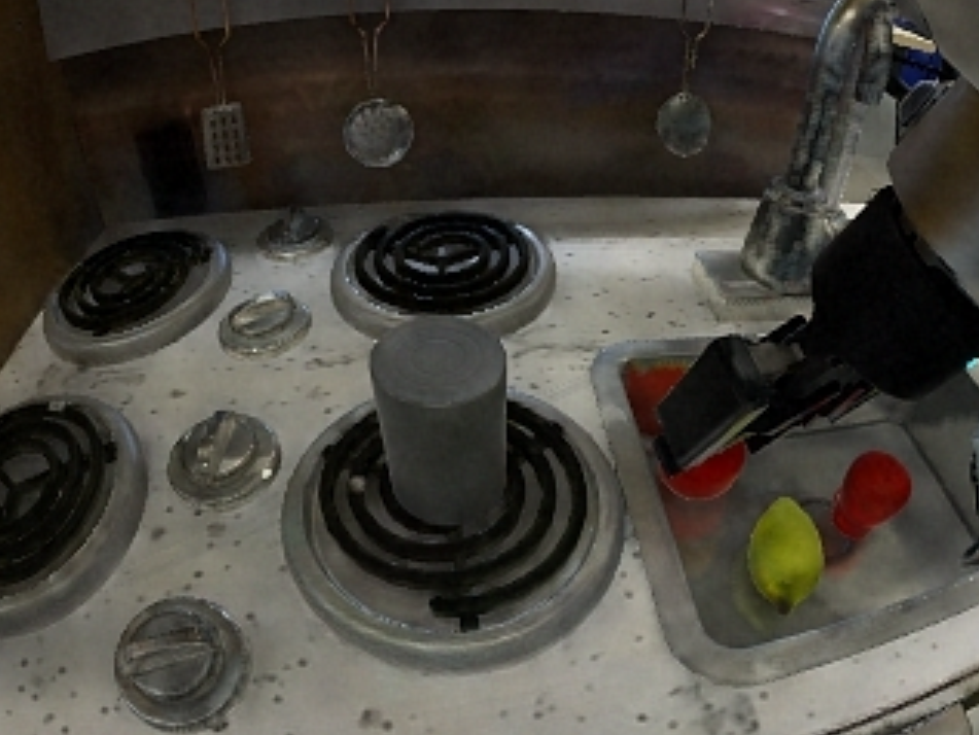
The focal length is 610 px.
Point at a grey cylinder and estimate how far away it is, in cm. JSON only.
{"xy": [449, 470], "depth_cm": 18.5}
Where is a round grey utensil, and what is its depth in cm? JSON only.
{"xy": [677, 115], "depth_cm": 36.3}
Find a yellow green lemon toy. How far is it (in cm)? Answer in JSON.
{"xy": [785, 582], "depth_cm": 25.0}
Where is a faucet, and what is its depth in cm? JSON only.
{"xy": [875, 23], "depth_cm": 28.8}
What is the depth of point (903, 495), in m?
0.27
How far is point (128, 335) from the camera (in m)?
0.28
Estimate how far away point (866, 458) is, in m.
0.29
